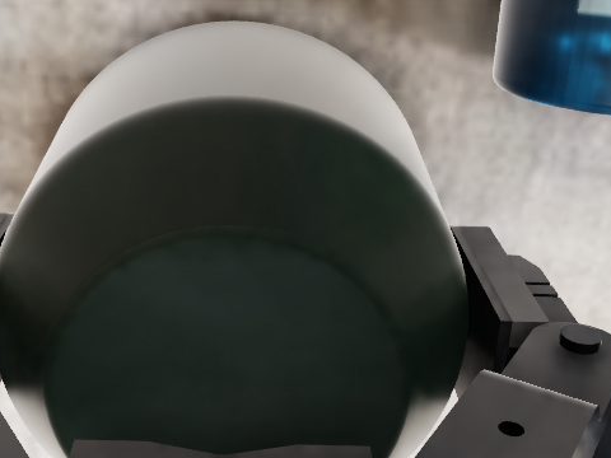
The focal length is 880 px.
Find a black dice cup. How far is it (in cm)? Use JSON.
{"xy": [313, 233], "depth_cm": 10.8}
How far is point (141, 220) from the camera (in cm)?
10.8
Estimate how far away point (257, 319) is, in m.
0.109
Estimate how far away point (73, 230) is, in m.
0.113
